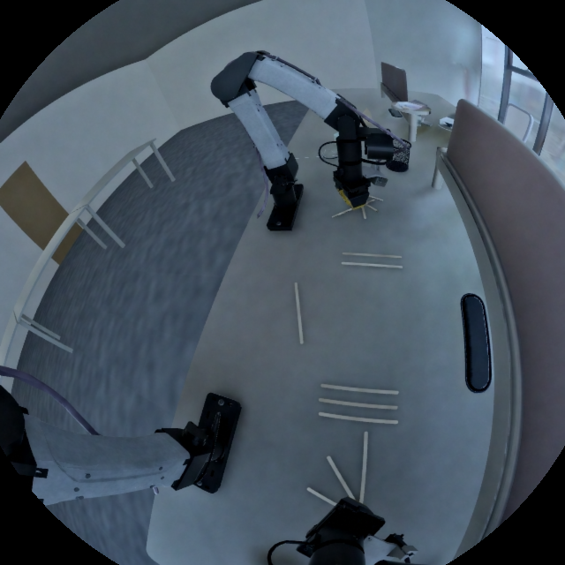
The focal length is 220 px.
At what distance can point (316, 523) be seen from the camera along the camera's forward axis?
22.0 cm

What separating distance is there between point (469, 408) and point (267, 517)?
0.409 meters

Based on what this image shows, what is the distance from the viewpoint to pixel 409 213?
528 mm

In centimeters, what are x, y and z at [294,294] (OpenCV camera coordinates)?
(2.5, 2.5, 48.0)

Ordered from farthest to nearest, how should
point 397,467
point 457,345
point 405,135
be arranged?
point 405,135 > point 457,345 > point 397,467

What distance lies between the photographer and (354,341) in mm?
394

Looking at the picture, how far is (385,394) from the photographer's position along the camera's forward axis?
0.327m

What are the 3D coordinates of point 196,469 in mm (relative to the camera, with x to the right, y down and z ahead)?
(-113, 245, 208)

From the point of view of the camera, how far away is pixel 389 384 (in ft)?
1.095

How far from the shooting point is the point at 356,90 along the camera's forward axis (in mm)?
1475

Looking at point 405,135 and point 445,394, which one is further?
point 405,135

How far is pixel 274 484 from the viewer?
0.916 ft

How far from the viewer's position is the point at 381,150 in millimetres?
387

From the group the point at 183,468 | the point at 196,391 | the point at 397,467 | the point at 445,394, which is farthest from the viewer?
the point at 196,391

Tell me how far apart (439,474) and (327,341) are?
1.123 feet

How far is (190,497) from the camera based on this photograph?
0.904ft

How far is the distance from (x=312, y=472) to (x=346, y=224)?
556mm

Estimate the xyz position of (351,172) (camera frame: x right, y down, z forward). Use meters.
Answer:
(0.159, -0.252, 0.456)

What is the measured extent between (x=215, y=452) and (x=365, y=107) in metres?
1.794

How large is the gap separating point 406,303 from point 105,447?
51.1 centimetres

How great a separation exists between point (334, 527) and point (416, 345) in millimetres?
330

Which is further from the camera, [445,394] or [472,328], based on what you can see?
[472,328]
